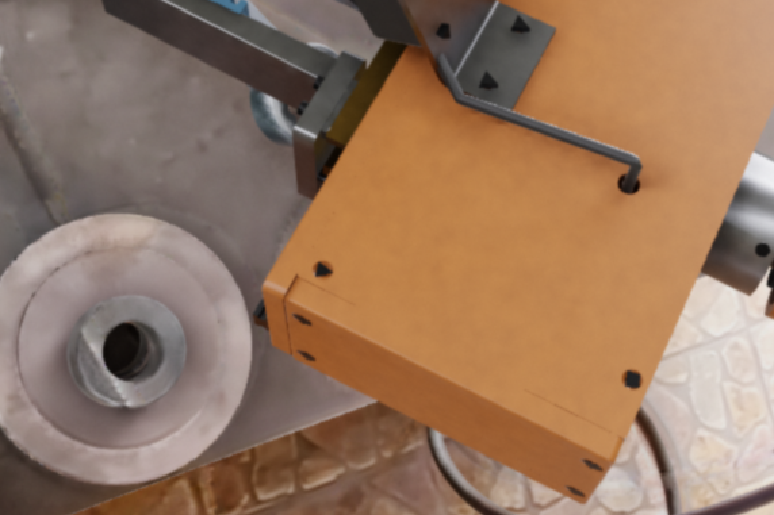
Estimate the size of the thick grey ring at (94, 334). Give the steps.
Real size: about 4.5 cm
Edge pixels: (66, 351), (186, 351)
Apparent size = 186 - 66 = 120 px
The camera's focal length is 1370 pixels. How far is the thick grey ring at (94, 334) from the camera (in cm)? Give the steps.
Depth = focal length * real size / apparent size = 1370 * 4.5 / 120 = 51.4 cm
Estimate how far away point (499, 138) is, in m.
0.326
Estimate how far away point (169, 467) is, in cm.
54.8
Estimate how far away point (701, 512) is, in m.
1.155
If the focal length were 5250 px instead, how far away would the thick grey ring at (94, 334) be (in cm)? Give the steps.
Depth = focal length * real size / apparent size = 5250 * 4.5 / 120 = 196.9 cm
